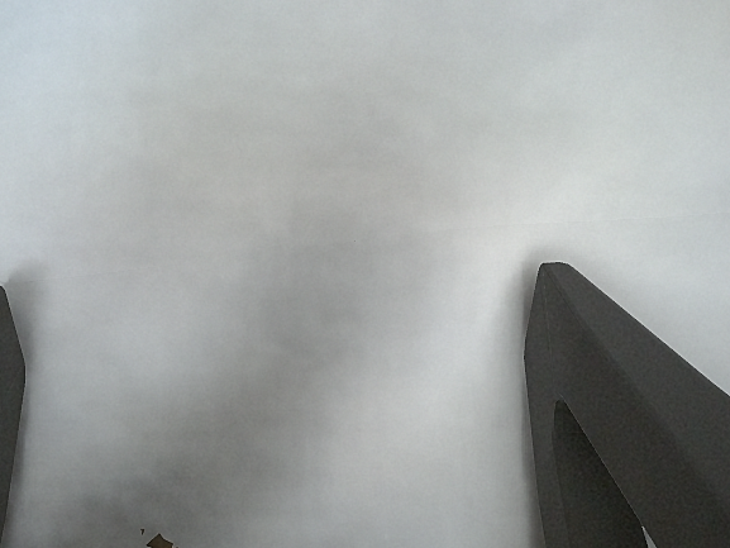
> In the actual world, the spot at (80, 110) is how far from the spot at (24, 516)?
1.9in
> In the actual world, the spot at (44, 489) is how far from the spot at (344, 5)?
2.7in
> In the actual world, the spot at (444, 166) is how far from the spot at (262, 498)?
1.8in
> Give me the depth of the spot at (262, 498).
4.5in
